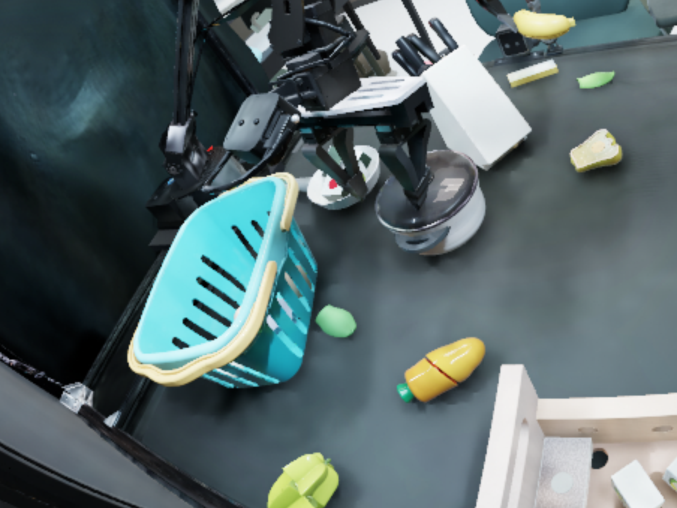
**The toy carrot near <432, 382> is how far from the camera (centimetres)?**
37.7 centimetres

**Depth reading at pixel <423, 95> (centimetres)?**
33.1 centimetres

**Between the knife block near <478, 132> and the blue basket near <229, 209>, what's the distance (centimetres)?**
32.7 centimetres

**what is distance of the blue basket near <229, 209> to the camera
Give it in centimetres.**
58.6 centimetres

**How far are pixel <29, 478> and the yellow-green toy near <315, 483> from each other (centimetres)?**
26.2 centimetres

